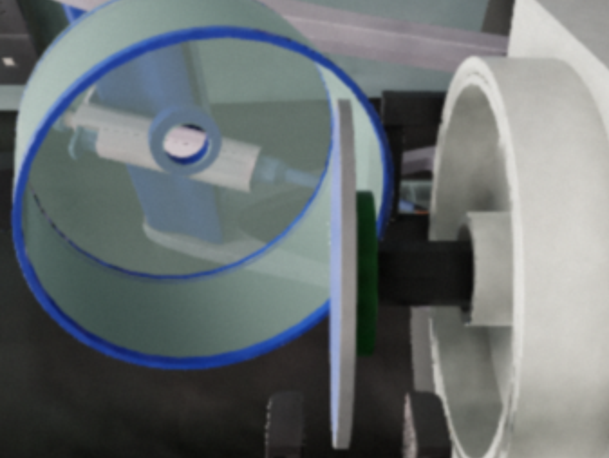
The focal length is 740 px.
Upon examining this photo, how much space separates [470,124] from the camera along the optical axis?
27.2 centimetres

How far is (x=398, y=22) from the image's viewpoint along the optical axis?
35.9 centimetres

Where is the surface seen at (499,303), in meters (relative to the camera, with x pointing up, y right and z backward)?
(-0.023, 0.060, -0.227)

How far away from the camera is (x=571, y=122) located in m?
0.186

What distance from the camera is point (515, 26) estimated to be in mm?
267

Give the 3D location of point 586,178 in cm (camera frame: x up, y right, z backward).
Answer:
(1.2, 6.9, -17.7)

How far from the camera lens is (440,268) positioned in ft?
0.761

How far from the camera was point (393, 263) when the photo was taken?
233mm

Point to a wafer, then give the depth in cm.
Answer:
(344, 250), 18.5 cm

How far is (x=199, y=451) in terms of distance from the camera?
2.940 feet

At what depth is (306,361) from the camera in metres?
0.945
